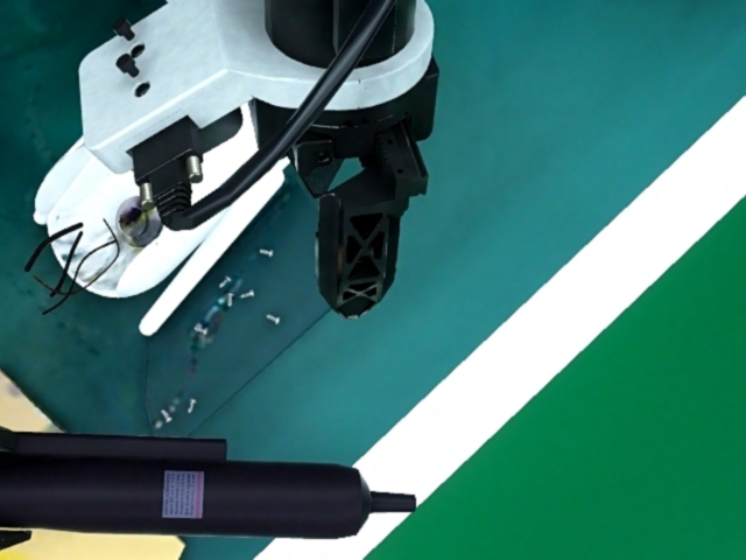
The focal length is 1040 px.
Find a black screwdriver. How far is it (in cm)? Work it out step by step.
Position in the image: (100, 502)
Endpoints: (160, 535), (164, 436)
Apparent size = √((164 - 160)² + (535 - 436)²) = 99 px
True size ≈ 4.3 cm
Distance from the camera = focal length · true size / apparent size = 1040 · 4.3 / 99 = 45.2 cm
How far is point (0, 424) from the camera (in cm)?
56.3
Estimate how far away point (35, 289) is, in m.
0.576
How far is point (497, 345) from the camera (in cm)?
56.6
